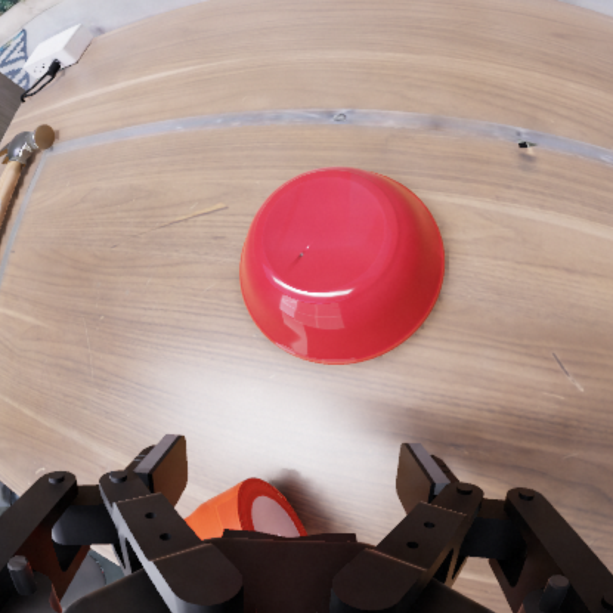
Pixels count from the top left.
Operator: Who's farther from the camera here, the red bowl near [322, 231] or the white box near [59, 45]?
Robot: the white box
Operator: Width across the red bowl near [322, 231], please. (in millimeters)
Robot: 148 mm
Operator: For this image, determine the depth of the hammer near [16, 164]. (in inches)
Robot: 17.0 in
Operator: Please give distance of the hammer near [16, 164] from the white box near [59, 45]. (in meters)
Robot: 0.252 m
